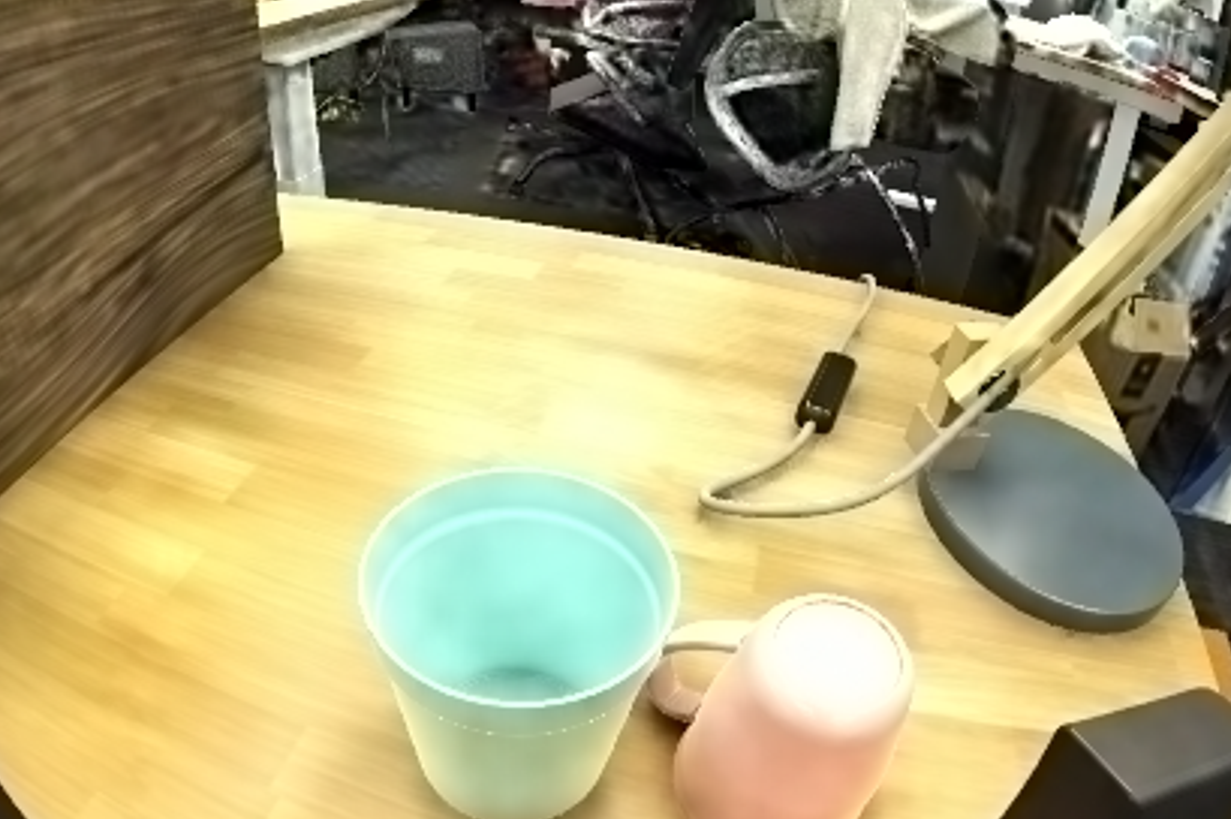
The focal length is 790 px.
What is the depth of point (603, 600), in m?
0.22
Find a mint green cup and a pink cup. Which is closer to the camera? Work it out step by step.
Mint green cup: pixel (543, 651), depth ≈ 24.1 cm
Pink cup: pixel (765, 754), depth ≈ 17.4 cm
Comparison: 17.4 < 24.1
Closer to the camera: pink cup
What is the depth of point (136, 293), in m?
0.38
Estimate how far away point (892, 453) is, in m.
0.35
